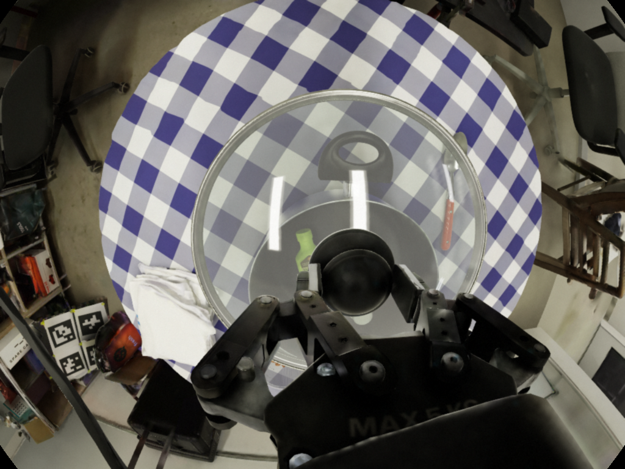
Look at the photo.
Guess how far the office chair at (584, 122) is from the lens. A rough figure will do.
Estimated at 51 cm.
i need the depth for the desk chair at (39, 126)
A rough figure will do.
The desk chair at (39, 126) sits about 52 cm away.
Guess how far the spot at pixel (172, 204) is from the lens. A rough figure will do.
It's about 38 cm away.
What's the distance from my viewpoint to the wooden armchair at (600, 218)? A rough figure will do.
That's 64 cm.
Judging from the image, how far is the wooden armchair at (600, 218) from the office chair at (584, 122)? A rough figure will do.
roughly 47 cm
